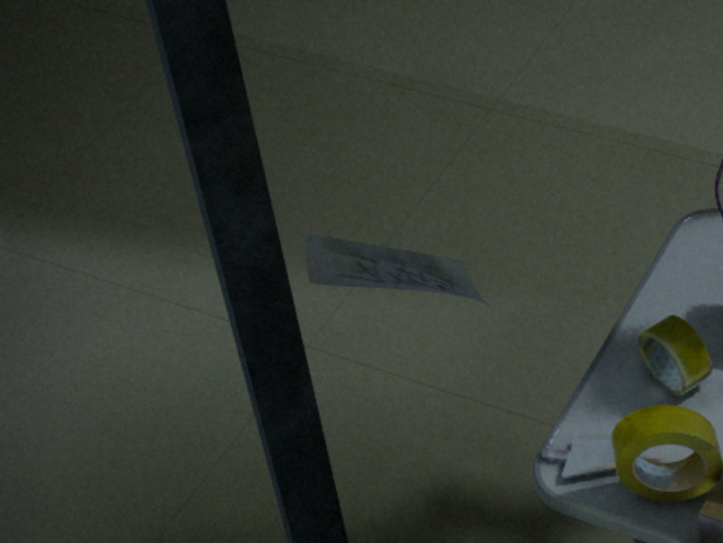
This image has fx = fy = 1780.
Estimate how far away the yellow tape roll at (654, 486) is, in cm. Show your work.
True size ≈ 13.2 cm
Edge pixels: (613, 454), (721, 454)
Size in the image = 721 - 613 = 108 px
Depth = focal length * true size / size in the image = 1780 * 13.2 / 108 = 217.6 cm
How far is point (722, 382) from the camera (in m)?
2.37
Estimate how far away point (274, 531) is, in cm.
318.0
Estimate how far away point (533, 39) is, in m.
4.18
